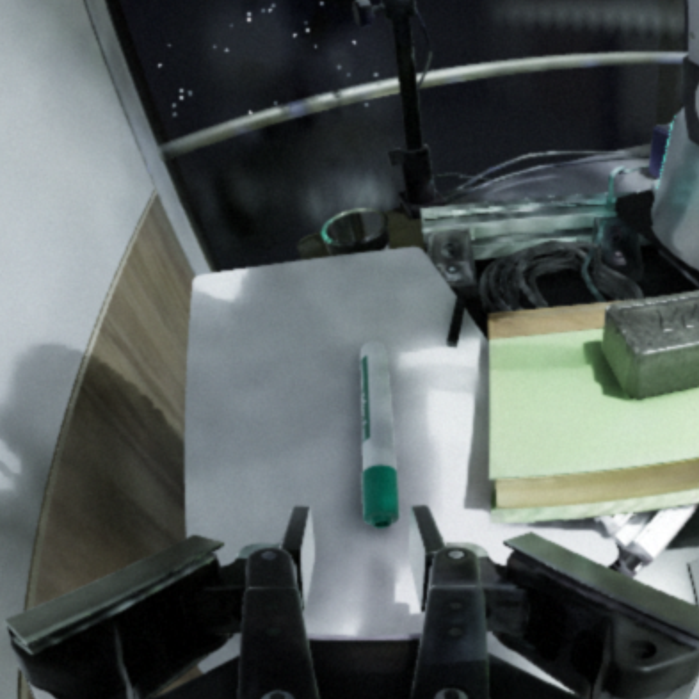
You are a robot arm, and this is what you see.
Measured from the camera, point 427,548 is 11.7 centimeters away.
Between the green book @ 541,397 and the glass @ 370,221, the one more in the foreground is the green book.
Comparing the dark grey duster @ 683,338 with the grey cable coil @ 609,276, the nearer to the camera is the dark grey duster.
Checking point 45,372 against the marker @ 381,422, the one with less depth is the marker @ 381,422.
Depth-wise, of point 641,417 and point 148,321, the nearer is point 641,417.
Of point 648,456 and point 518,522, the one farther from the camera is point 518,522.
